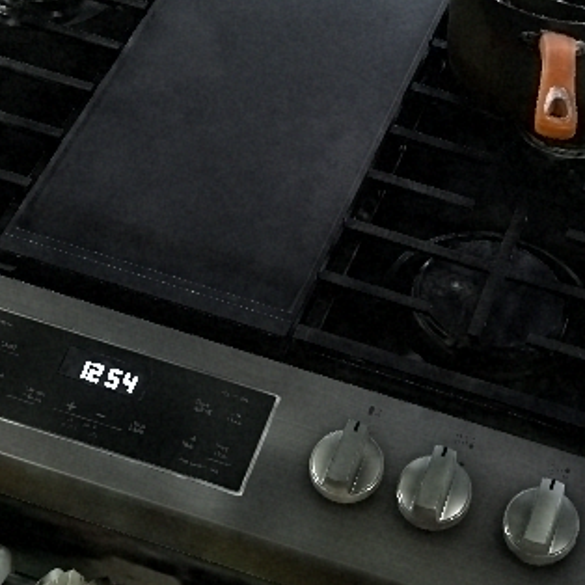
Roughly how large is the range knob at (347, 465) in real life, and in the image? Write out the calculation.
Real size ≈ 5.4 cm
Opposite edges: (315, 488), (378, 444)
Size in pixels = √((378 − 315)² + (488 − 444)²) = 77 px
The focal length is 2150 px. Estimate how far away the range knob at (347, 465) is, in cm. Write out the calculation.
Distance from the camera = focal length × real size / size in pixels = 2150 × 5.4 / 77 = 150.8 cm
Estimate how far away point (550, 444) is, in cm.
154.7
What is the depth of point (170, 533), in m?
1.514
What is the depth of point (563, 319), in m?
1.656
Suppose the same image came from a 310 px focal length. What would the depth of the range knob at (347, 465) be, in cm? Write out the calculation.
Distance from the camera = focal length × real size / size in pixels = 310 × 5.4 / 77 = 21.7 cm
